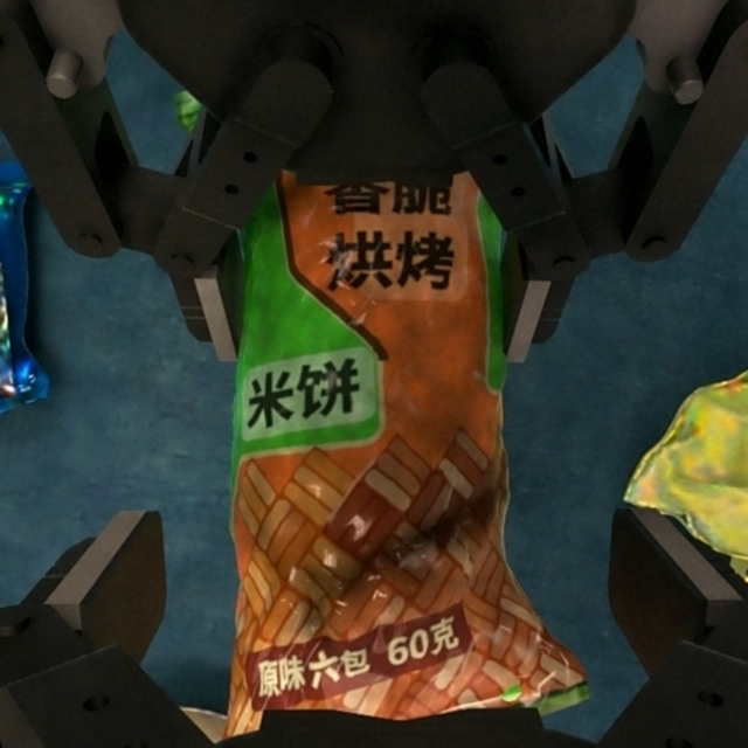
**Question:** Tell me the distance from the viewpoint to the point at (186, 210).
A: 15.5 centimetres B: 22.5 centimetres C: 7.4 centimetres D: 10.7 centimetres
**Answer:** A

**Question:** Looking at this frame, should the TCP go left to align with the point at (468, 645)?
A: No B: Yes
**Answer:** A

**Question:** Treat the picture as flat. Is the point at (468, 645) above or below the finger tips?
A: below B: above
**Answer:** A

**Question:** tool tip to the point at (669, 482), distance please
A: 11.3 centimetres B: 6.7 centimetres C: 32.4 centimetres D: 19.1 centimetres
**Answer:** D

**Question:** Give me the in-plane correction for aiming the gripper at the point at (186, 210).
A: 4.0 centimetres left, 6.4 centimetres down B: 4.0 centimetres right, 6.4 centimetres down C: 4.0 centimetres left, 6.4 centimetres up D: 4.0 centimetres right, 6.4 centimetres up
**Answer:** C

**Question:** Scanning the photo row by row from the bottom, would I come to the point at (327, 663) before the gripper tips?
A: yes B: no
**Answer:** A

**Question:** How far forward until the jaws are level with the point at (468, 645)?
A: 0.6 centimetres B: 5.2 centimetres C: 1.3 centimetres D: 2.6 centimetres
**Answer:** D

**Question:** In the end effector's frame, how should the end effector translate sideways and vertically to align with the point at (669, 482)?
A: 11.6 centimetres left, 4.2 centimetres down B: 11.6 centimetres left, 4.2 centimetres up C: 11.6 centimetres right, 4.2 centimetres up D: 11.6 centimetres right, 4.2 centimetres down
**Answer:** D

